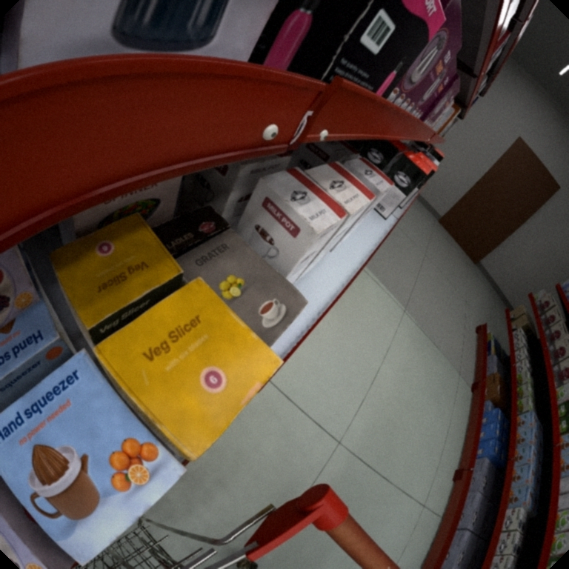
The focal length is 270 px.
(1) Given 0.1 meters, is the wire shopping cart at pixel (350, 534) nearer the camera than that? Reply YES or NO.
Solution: NO.
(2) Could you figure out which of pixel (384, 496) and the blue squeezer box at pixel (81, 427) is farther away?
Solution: Pixel (384, 496).
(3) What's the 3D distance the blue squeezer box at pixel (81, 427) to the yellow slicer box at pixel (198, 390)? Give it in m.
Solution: Around 0.097 meters.
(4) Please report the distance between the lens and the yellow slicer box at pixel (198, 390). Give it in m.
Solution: Around 0.182 meters.
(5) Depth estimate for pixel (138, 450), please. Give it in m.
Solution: Around 0.146 meters.
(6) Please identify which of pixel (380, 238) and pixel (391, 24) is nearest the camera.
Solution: Pixel (391, 24).
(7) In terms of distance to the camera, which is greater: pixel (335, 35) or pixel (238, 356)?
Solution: Pixel (238, 356).
